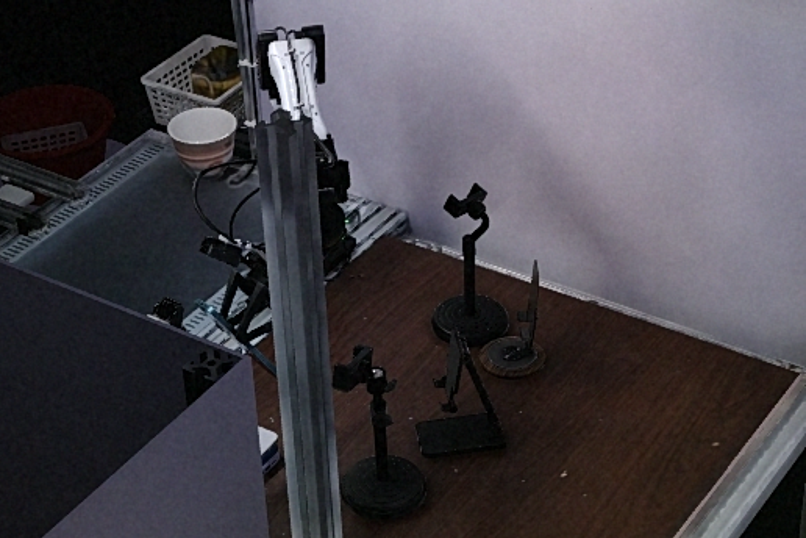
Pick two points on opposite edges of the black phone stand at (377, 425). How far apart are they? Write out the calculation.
Physical size ≈ 22.6 cm
Edge pixels: (371, 347), (386, 518)
Size in pixels = √((386 - 371)² + (518 - 347)²) = 172 px
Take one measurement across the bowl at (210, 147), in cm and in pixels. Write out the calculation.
Physical size ≈ 11.4 cm
Edge pixels: (175, 151), (237, 122)
Size in pixels = √((237 - 175)² + (151 - 122)²) = 68 px
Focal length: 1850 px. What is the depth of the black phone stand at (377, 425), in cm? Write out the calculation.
Depth = focal length × physical size / size in pixels = 1850 × 22.6 / 172 = 243.1 cm
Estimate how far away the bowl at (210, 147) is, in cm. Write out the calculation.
Depth = focal length × physical size / size in pixels = 1850 × 11.4 / 68 = 310.1 cm
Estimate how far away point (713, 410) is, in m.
2.542
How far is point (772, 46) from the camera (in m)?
2.436
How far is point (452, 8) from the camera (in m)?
2.720
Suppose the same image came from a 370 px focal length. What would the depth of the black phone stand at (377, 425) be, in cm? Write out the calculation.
Depth = focal length × physical size / size in pixels = 370 × 22.6 / 172 = 48.6 cm
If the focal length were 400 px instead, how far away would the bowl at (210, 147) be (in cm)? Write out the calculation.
Depth = focal length × physical size / size in pixels = 400 × 11.4 / 68 = 67.1 cm
